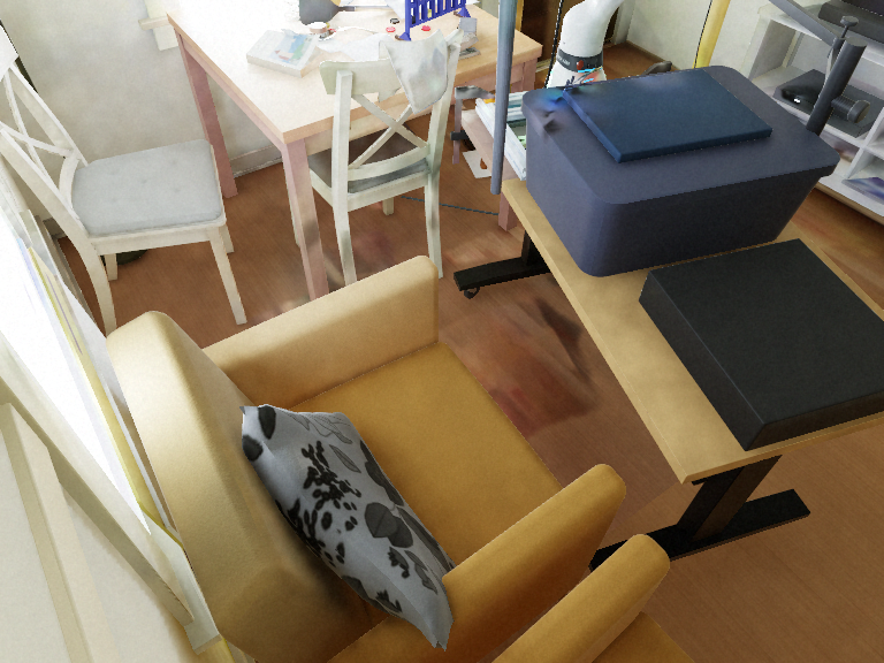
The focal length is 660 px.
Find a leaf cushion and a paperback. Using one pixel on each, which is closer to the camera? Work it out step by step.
Leaf cushion: pixel (349, 486), depth ≈ 109.1 cm
Paperback: pixel (297, 48), depth ≈ 195.2 cm
Depths: 109.1 < 195.2
Closer to the camera: leaf cushion
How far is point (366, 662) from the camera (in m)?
0.982
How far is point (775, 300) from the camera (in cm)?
125.3
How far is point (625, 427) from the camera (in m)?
2.023
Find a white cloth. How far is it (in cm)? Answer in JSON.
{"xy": [417, 74], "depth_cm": 169.6}
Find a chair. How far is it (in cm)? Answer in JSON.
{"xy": [375, 75], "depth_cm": 168.5}
